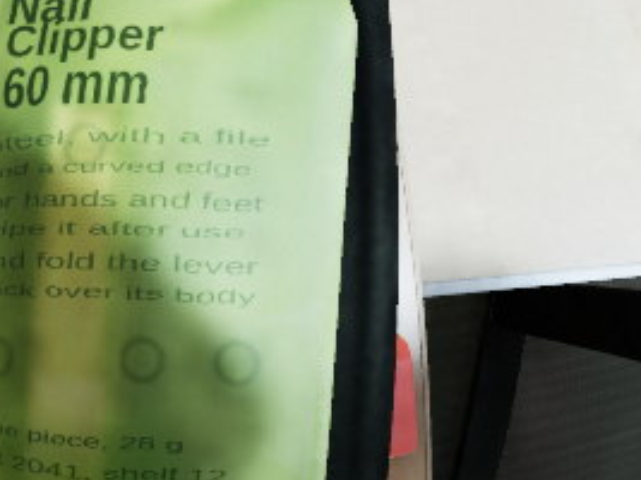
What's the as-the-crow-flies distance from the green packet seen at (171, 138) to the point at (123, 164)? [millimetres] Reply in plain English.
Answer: The actual distance between the green packet seen at (171, 138) and the point at (123, 164) is close to 7 mm.
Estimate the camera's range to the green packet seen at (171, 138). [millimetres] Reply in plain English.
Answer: The scene depth at the green packet seen at (171, 138) is 77 mm.
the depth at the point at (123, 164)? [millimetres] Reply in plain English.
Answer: The image puts the point at (123, 164) at a depth of 76 mm.
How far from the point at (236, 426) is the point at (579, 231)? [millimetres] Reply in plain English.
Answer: From the point at (579, 231) to the point at (236, 426) it is 314 mm.
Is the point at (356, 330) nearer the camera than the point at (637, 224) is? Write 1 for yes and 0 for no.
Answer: 1
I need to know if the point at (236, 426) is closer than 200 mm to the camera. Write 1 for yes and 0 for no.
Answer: 1
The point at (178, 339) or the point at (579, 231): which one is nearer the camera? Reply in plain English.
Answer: Of the point at (178, 339) and the point at (579, 231), the shallower in depth is the point at (178, 339).
